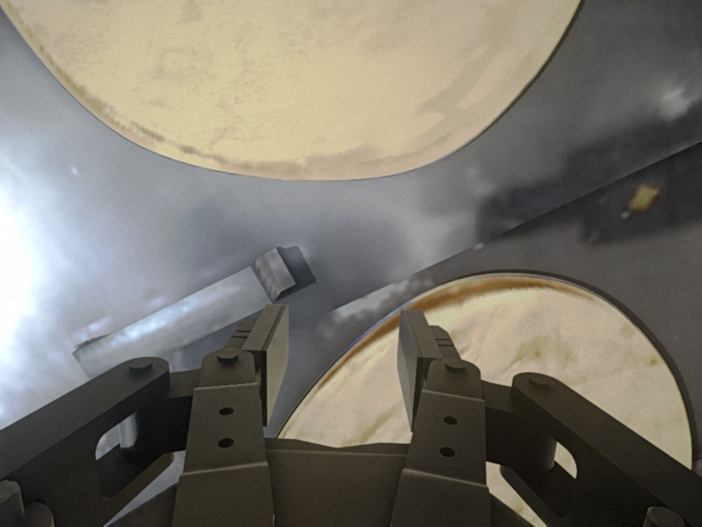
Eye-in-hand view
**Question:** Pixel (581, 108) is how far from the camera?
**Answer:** around 20.7 centimeters

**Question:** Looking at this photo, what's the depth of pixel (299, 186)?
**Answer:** around 21.9 centimeters

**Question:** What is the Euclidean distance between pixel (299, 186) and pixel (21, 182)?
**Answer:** around 12.9 centimeters

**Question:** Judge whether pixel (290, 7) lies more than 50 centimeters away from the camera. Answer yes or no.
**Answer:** no

